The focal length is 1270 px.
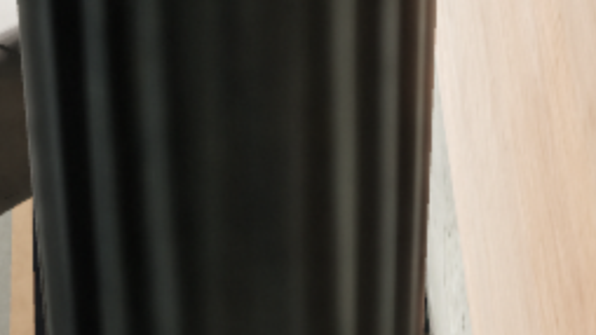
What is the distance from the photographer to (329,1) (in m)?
0.150

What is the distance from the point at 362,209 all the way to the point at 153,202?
0.026 m

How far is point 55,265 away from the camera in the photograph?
0.548ft

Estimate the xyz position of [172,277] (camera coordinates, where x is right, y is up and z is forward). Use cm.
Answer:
(-1.6, -1.4, 15.8)

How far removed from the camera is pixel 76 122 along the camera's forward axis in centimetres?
15.6

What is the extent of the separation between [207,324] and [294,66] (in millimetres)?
35

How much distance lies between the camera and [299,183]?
155mm

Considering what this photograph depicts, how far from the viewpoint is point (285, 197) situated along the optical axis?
0.508 ft

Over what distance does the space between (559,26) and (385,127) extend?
0.624m

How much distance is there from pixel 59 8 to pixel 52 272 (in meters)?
0.037

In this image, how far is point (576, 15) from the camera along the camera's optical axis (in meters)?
0.718

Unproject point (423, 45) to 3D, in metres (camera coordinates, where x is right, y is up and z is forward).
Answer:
(0.016, 0.016, 0.163)

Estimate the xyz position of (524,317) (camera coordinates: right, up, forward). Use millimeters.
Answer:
(166, -110, 935)

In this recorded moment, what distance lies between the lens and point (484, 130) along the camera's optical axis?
105.6 centimetres

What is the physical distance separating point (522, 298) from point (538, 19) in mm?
227

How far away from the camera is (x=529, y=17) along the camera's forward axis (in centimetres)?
84.7

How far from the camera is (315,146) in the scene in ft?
0.505

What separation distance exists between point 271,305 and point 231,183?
0.055ft
